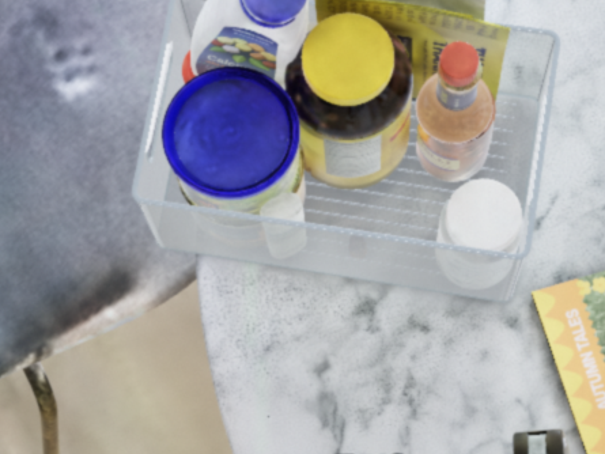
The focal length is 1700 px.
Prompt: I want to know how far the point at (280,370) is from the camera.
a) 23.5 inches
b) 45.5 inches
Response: b)

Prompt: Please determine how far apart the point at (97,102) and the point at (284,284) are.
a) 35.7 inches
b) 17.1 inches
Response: b)

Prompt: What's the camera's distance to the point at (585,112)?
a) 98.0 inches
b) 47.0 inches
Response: b)

